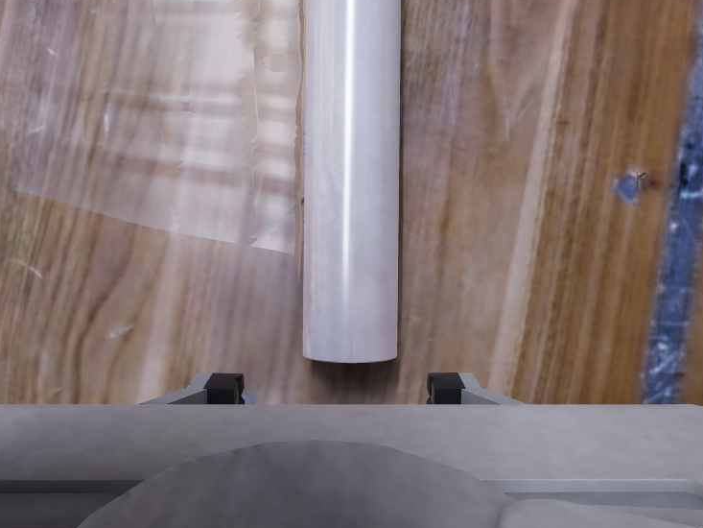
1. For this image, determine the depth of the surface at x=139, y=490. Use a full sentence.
Looking through the camera, the surface at x=139, y=490 is about 7.4 cm away.
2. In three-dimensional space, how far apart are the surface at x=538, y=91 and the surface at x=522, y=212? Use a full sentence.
distance from the surface at x=538, y=91 to the surface at x=522, y=212 is roughly 6.3 cm
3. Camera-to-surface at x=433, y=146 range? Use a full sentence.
The surface at x=433, y=146 sits 31.6 cm from the camera.
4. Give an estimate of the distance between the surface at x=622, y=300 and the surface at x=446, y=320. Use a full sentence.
The segment joining the surface at x=622, y=300 and the surface at x=446, y=320 has a length of 9.1 cm.
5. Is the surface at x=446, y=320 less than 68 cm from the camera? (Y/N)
Y
